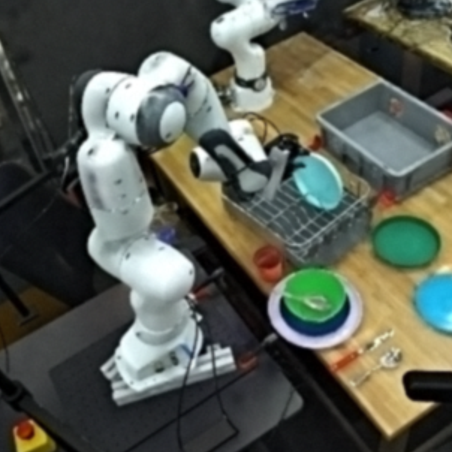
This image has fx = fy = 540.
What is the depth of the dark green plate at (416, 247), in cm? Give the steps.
Physical size ≈ 18.8 cm
Edge pixels: (371, 241), (441, 241)
Apparent size = 441 − 371 = 70 px
Distance = focal length × physical size ÷ apparent size = 540 × 18.8 ÷ 70 = 145.0 cm
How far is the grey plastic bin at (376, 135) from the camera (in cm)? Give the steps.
Physical size ≈ 42.7 cm
Edge pixels: (330, 104), (444, 173)
Apparent size = √((444 − 330)² + (173 − 104)²) = 133 px
Distance = focal length × physical size ÷ apparent size = 540 × 42.7 ÷ 133 = 173.4 cm
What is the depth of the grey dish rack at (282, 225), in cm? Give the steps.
Physical size ≈ 36.0 cm
Edge pixels: (254, 233), (378, 198)
Apparent size = √((378 − 254)² + (233 − 198)²) = 129 px
Distance = focal length × physical size ÷ apparent size = 540 × 36.0 ÷ 129 = 150.7 cm
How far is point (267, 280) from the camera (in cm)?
154.1
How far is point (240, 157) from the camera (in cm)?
112.7
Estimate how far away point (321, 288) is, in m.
1.48
